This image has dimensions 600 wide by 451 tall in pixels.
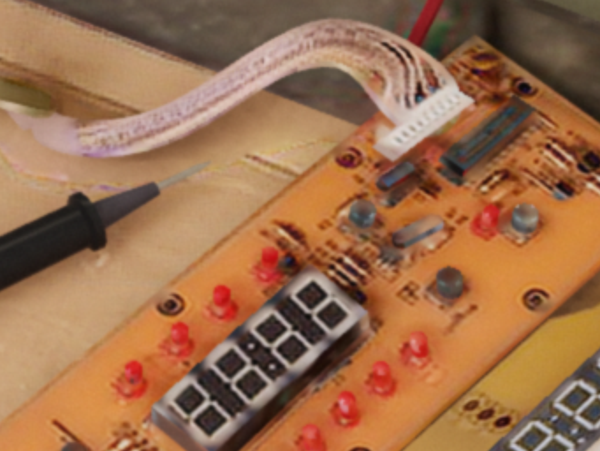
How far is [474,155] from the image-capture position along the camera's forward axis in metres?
0.666

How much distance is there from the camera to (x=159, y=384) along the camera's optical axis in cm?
62.4

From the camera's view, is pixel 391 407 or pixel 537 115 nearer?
pixel 391 407

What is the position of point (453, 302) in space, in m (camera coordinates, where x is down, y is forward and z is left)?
(0.017, 0.645, -0.034)

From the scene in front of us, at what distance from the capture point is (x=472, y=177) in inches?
26.26

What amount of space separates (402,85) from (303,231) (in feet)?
0.145

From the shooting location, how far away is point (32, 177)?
66.1 centimetres

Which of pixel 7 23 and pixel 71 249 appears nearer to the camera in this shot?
pixel 71 249

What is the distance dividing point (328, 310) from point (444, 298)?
3.0 cm

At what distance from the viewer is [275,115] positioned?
26.71 inches

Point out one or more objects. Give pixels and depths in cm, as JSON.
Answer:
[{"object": "black multimeter probe", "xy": [90, 224], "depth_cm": 64.2}]

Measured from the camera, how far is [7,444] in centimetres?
61.2

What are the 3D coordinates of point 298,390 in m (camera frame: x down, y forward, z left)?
(0.036, 0.624, 0.000)

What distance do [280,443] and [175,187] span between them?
0.075 m

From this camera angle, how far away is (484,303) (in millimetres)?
645

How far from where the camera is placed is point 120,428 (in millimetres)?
617

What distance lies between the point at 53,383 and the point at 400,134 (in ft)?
0.340

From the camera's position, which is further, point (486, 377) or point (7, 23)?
point (7, 23)
